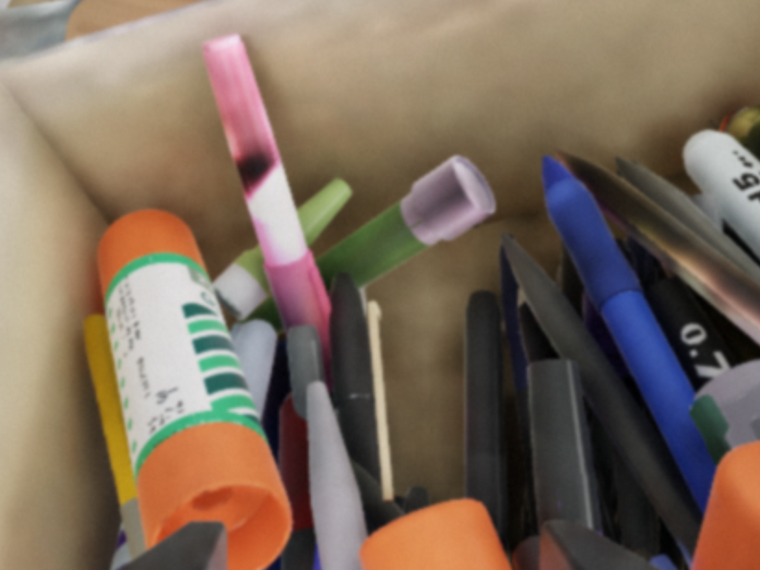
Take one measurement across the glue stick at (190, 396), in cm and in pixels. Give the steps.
Physical size: about 2.5 cm
Opposite edges: (122, 409), (247, 387)
Size in the image = sqrt((247 - 122)^2 + (409 - 387)^2) = 127 px
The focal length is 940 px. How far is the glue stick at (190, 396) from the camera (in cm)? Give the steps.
Depth = focal length * physical size / size in the image = 940 * 2.5 / 127 = 18.5 cm
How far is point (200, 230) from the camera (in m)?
0.267
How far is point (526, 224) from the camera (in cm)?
27.5
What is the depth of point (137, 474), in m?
0.173
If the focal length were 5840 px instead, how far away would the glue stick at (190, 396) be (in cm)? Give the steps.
Depth = focal length * physical size / size in the image = 5840 * 2.5 / 127 = 115.0 cm
